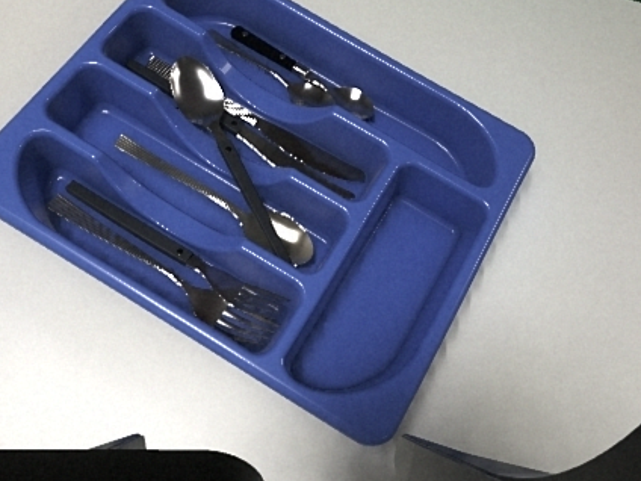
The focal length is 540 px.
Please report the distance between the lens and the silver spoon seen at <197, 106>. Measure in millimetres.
451 millimetres
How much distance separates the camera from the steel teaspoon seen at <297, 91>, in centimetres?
48.5 centimetres
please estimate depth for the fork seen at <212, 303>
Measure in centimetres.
40.2 centimetres
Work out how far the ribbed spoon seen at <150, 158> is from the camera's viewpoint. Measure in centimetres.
43.7 centimetres
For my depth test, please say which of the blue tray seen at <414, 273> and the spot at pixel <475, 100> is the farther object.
the spot at pixel <475, 100>
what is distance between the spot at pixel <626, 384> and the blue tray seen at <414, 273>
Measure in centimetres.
19.1 centimetres
